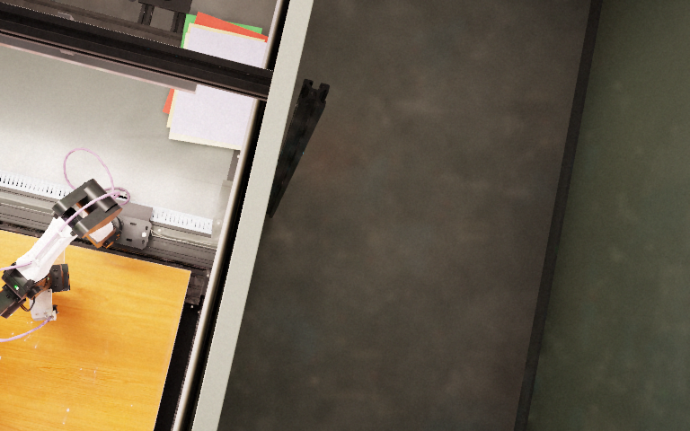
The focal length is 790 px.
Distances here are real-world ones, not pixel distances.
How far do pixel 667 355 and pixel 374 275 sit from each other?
115.7cm

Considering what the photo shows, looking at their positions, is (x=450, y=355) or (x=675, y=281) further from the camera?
(x=450, y=355)

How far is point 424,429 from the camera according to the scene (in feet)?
9.64

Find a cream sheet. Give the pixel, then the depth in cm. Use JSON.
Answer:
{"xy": [213, 143], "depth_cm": 216.2}

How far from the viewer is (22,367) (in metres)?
2.05

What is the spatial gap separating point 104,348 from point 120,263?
0.23 metres

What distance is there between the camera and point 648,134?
2471 mm

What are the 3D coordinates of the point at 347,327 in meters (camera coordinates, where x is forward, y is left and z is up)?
(2.935, -0.008, -0.414)

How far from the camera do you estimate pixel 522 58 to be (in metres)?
3.12

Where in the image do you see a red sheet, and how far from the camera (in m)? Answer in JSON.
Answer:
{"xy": [202, 17], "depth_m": 2.186}

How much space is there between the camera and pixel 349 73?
9.931ft

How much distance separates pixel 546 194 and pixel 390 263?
67.6 centimetres

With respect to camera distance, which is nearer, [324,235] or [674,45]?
[674,45]

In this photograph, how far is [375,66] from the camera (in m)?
3.04

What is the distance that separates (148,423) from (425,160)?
1.47 m

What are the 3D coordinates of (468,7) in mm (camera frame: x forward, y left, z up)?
(3115, -485, 816)

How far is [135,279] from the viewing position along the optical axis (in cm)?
211.2

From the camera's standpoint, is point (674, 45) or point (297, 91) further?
point (297, 91)

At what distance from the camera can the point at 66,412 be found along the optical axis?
6.751ft
